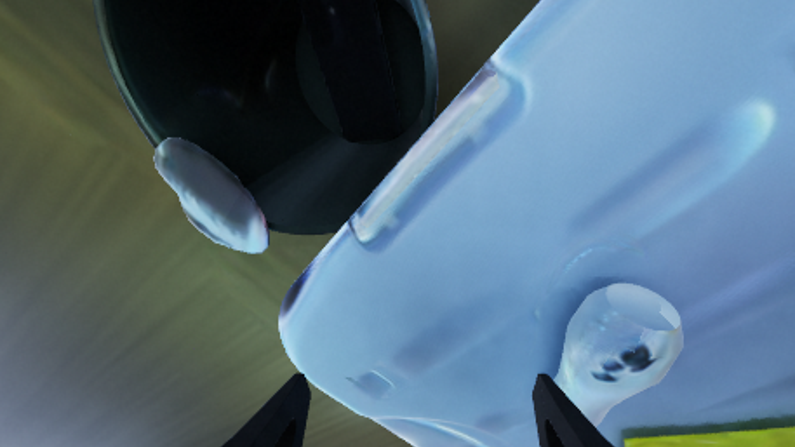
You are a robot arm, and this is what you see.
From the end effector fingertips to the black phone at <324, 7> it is 17.3 inches.
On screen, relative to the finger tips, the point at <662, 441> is lower.
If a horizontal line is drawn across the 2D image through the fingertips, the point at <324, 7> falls above it.
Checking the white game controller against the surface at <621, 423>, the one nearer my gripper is the white game controller.
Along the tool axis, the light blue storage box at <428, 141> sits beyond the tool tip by 4.1 inches.
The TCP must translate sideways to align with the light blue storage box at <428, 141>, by 0.1 inches to the right.
